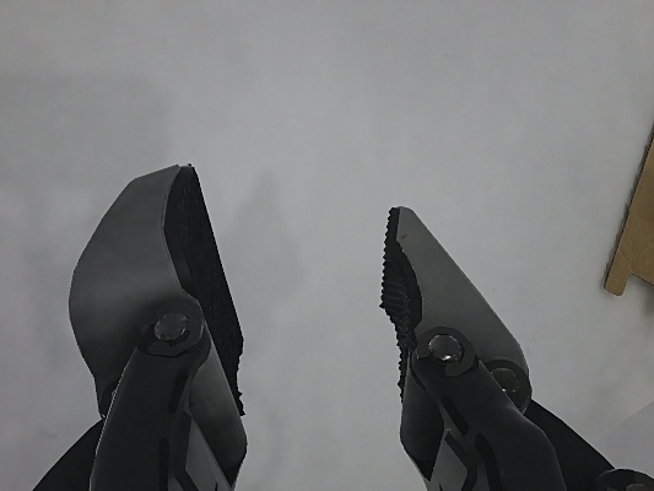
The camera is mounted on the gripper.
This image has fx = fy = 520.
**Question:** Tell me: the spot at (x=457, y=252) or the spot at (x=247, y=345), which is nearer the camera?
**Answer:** spot at (x=247, y=345)

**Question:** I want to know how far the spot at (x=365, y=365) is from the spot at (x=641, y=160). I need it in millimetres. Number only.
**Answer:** 266

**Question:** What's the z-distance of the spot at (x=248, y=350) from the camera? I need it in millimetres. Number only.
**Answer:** 244

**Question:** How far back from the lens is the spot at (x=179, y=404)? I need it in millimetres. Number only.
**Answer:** 72

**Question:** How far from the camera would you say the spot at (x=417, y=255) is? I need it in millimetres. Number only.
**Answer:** 106

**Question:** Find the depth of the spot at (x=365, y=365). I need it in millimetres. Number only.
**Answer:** 276

